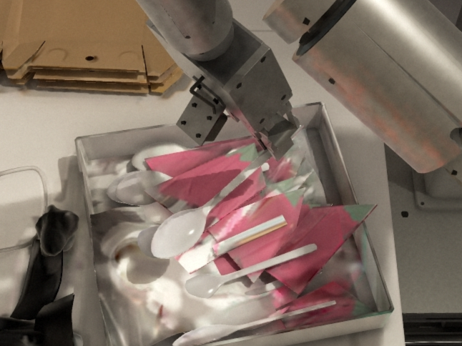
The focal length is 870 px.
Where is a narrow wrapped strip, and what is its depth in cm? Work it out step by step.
Pixel: (239, 241)
Edges: (214, 251), (285, 219)
Apparent size = √((285 − 214)² + (251 − 219)²) = 78 px
Actual size ≈ 7.4 cm
Depth = focal length × actual size ÷ apparent size = 870 × 7.4 ÷ 78 = 82.5 cm
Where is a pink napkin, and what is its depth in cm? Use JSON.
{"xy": [247, 256], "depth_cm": 80.5}
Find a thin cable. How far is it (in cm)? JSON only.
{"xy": [20, 169], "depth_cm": 87.1}
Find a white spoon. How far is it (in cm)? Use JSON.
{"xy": [179, 226], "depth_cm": 73.8}
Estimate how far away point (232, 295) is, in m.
0.79
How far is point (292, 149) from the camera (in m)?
0.90
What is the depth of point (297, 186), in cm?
84.9
